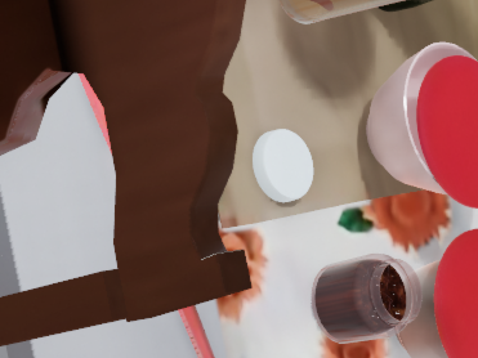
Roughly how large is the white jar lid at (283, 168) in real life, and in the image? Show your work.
Real span: about 5.6 cm
Endpoints: (274, 130), (291, 200)
Apparent span = sqrt((291 - 274)^2 + (200 - 130)^2) = 72 px
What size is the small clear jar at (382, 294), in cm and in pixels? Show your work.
Real span: about 8.7 cm
Endpoints: (312, 306), (421, 288)
Apparent span = sqrt((421 - 312)^2 + (306 - 288)^2) = 110 px
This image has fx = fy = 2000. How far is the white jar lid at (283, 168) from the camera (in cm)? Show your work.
Depth = focal length * real span / apparent span = 2000 * 5.6 / 72 = 155.6 cm
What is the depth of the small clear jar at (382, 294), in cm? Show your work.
Depth = focal length * real span / apparent span = 2000 * 8.7 / 110 = 158.2 cm
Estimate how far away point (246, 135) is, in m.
1.548
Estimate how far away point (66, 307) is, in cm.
124.9
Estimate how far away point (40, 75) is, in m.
1.248
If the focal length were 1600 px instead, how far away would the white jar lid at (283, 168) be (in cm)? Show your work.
Depth = focal length * real span / apparent span = 1600 * 5.6 / 72 = 124.4 cm
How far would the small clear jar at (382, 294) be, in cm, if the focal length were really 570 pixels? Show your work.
Depth = focal length * real span / apparent span = 570 * 8.7 / 110 = 45.1 cm
